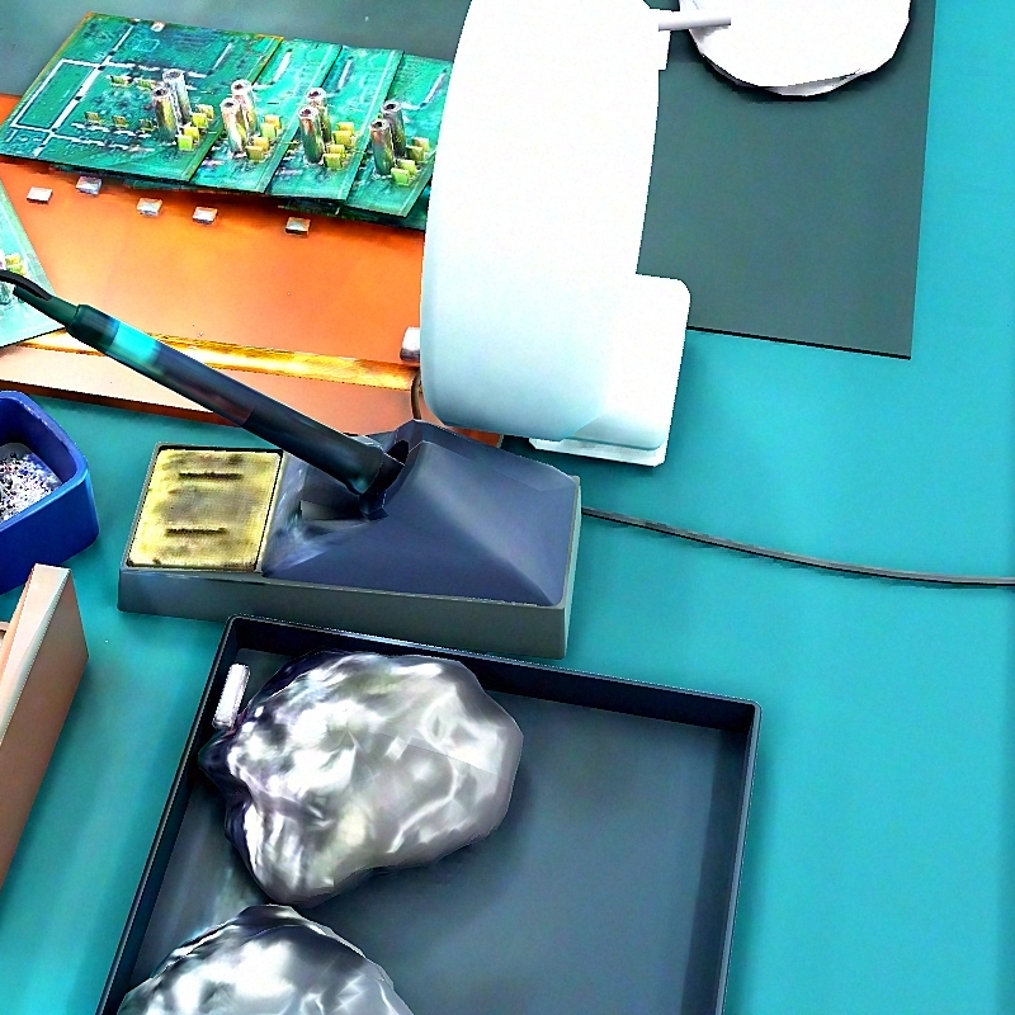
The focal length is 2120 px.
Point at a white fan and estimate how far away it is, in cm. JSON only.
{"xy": [520, 221], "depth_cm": 83.5}
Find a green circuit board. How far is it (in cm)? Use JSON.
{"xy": [98, 83], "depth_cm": 115.7}
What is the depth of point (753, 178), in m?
1.12
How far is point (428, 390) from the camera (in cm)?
89.7
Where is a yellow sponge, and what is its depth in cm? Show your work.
Position in the image: (215, 489)
Edges: (142, 507), (268, 512)
Apparent span = sqrt((268 - 142)^2 + (512 - 507)^2) = 126 px
Physical span: about 5.8 cm
Distance = focal length * physical span / apparent span = 2120 * 5.8 / 126 = 97.6 cm
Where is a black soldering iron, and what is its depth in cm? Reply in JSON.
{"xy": [338, 447], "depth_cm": 89.5}
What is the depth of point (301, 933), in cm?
80.1
